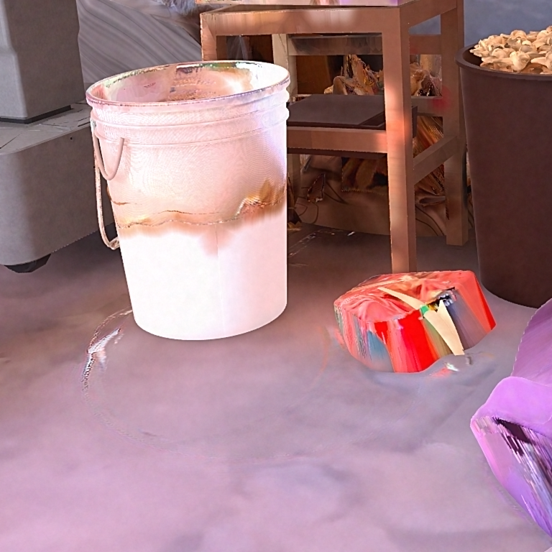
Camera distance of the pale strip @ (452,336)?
It's 4.5 feet away.
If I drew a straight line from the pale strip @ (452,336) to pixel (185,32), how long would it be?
It comes to 3.6 feet.
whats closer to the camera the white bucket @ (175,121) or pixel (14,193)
It looks like the white bucket @ (175,121) is nearer.
